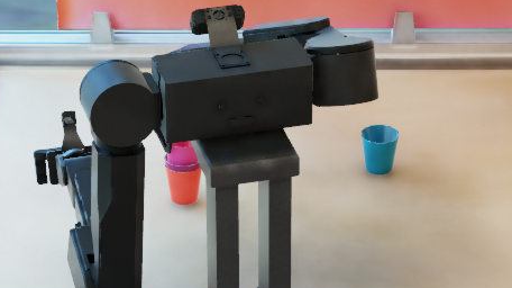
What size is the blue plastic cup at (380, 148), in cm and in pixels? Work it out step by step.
Actual size ≈ 10.8 cm
Edges: (380, 124), (380, 175)
Apparent size = 175 - 124 = 51 px
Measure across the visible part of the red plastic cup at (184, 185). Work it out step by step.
Actual size ≈ 6.5 cm
Edges: (168, 184), (199, 187)
Apparent size = √((199 - 168)² + (187 - 184)²) = 31 px
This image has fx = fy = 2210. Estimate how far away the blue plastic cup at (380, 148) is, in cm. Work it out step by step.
Distance from the camera = focal length × actual size / apparent size = 2210 × 10.8 / 51 = 468.0 cm
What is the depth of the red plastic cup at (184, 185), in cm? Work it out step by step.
Distance from the camera = focal length × actual size / apparent size = 2210 × 6.5 / 31 = 463.4 cm
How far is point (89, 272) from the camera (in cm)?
394.7
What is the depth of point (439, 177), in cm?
460.3
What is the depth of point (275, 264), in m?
3.875
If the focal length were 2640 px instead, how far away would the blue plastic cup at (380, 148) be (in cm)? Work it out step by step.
Distance from the camera = focal length × actual size / apparent size = 2640 × 10.8 / 51 = 559.1 cm
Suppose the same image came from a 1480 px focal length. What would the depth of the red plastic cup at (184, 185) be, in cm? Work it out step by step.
Distance from the camera = focal length × actual size / apparent size = 1480 × 6.5 / 31 = 310.3 cm
